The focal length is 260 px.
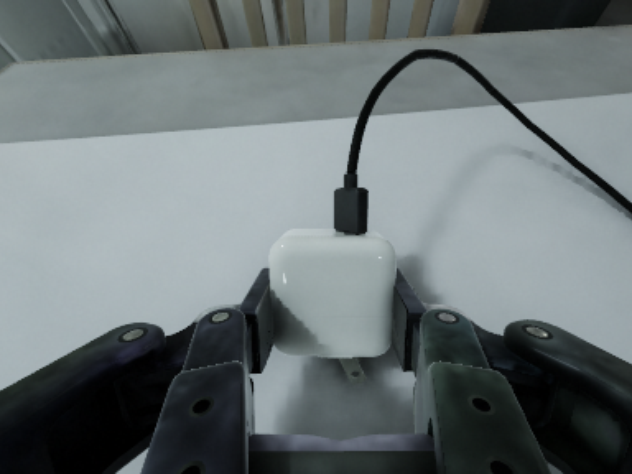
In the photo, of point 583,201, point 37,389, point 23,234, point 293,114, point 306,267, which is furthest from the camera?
point 293,114

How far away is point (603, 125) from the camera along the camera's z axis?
0.612 ft

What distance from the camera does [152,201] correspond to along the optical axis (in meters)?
0.182

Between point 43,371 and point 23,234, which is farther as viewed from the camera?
point 23,234

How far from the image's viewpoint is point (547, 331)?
58 millimetres

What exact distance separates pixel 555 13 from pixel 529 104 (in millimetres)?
1196

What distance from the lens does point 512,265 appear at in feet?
0.443

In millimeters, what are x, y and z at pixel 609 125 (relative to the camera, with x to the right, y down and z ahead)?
(221, -83, 186)

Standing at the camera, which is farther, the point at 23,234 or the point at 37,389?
the point at 23,234

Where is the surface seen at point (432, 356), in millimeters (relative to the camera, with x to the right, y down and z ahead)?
(24, 24, 53)

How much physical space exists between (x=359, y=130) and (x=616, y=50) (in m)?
0.379

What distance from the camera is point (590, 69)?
0.244 m

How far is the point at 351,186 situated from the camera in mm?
95

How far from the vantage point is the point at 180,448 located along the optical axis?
0.033m

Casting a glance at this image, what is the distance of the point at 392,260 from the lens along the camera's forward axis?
88mm

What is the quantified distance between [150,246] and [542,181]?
0.250 m

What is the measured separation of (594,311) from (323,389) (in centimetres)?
13.3
